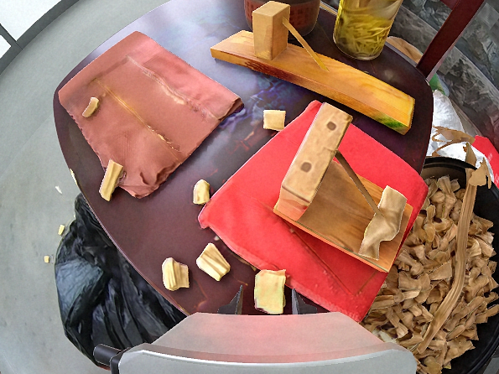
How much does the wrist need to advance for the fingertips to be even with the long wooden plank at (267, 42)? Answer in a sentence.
Projected onto the approach axis, the distance from the fingertips to the long wooden plank at (267, 42) comes to 2.9 inches.
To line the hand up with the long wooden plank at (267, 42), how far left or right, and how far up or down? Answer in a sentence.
The sideways and vertical offset from the gripper's axis to the long wooden plank at (267, 42) is 0.0 inches to the right and 8.4 inches up.
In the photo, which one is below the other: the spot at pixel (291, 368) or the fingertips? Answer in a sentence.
In the photo, the spot at pixel (291, 368) is below the fingertips.
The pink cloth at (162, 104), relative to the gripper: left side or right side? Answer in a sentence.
The side of the gripper that the pink cloth at (162, 104) is on is the left.
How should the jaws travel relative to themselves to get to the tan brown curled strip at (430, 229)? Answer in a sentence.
In the tool frame, the tan brown curled strip at (430, 229) is offset from the fingertips by 8.8 inches to the right, 0.1 inches up and 4.1 inches forward.
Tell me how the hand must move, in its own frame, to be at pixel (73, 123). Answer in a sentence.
It's 9.7 inches to the left, 5.8 inches up and 3.3 inches forward.
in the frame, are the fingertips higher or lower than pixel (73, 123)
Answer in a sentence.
In the frame, the fingertips appear lower than pixel (73, 123).
